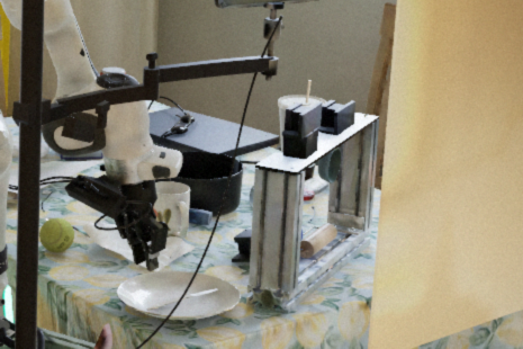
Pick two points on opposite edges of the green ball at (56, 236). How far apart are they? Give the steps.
Real size ≈ 6.5 cm
Edge pixels: (56, 217), (56, 251)
Apparent size = 251 - 217 = 34 px
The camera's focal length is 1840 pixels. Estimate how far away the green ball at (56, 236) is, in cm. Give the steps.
Distance from the camera = focal length × real size / apparent size = 1840 × 6.5 / 34 = 351.8 cm
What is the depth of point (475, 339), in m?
3.604
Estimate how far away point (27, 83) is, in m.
2.584
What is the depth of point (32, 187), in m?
2.629
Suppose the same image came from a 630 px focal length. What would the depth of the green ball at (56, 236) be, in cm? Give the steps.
Distance from the camera = focal length × real size / apparent size = 630 × 6.5 / 34 = 120.4 cm
